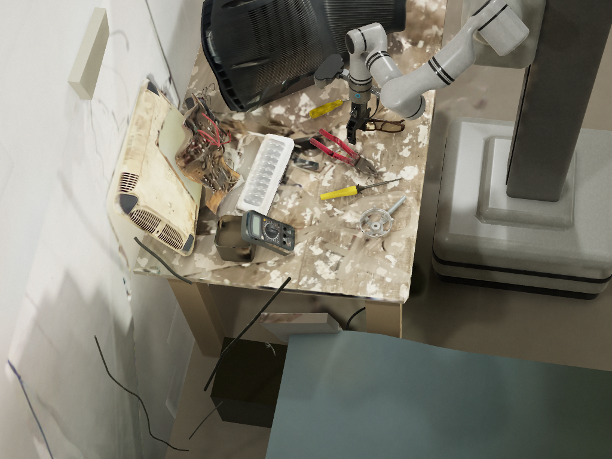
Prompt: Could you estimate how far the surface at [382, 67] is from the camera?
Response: About 2.11 m.

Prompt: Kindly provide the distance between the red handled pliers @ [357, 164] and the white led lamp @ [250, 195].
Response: About 0.29 m.

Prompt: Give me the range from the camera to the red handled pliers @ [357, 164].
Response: About 2.47 m.

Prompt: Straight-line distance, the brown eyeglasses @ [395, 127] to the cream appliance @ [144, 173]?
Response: About 0.70 m.

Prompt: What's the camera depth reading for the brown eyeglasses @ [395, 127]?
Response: About 2.52 m.

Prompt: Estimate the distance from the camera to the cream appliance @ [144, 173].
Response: About 2.24 m.

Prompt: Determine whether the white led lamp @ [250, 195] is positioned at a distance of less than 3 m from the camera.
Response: Yes.

